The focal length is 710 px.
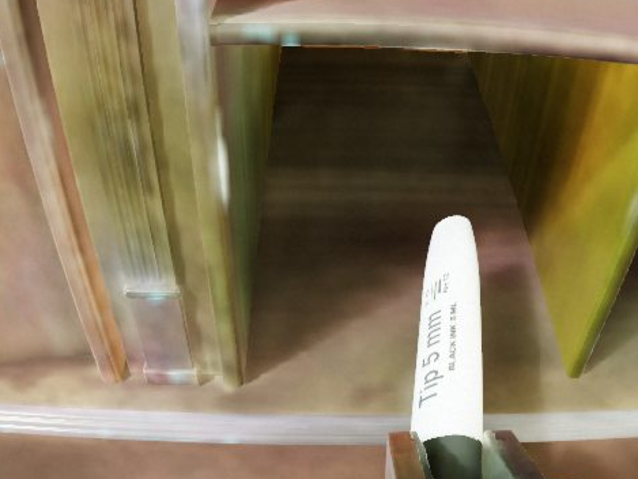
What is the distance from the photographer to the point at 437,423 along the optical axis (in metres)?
0.171

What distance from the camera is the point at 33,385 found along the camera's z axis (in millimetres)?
234

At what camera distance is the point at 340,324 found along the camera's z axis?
25.7cm

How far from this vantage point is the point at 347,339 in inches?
9.91

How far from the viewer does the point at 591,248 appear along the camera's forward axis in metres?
0.221

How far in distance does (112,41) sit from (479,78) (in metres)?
0.274

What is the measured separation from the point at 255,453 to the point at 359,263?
0.300 feet

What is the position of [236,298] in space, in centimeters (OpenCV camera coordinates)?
(-2.5, 1.8, 21.4)

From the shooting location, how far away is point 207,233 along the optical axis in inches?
7.43

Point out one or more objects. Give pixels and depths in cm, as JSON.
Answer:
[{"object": "white marker", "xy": [450, 278], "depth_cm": 20.7}]

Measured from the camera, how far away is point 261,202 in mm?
305

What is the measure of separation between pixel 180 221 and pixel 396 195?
14.1 cm

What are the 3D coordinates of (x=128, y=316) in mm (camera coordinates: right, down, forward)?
(-60, 24, 218)

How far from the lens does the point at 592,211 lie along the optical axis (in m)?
0.220
